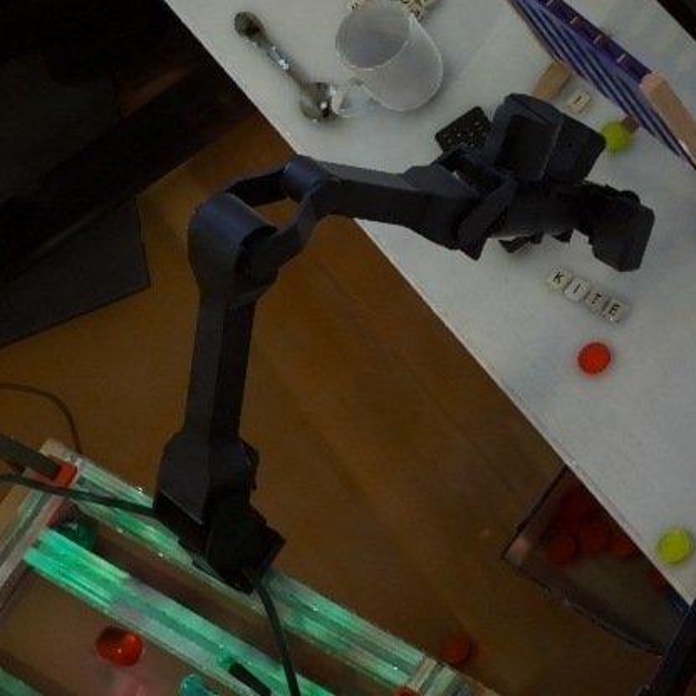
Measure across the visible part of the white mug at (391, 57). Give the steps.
True size: about 10.5 cm
Edges: (338, 57), (441, 57)
Apparent size = 441 - 338 = 103 px
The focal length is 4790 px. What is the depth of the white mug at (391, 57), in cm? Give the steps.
Distance from the camera = focal length * true size / apparent size = 4790 * 10.5 / 103 = 488.3 cm
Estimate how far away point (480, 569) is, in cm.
518.4
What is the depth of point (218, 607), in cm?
440.7
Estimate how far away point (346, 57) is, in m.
4.679
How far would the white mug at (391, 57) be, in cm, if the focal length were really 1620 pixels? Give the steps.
Distance from the camera = focal length * true size / apparent size = 1620 * 10.5 / 103 = 165.1 cm
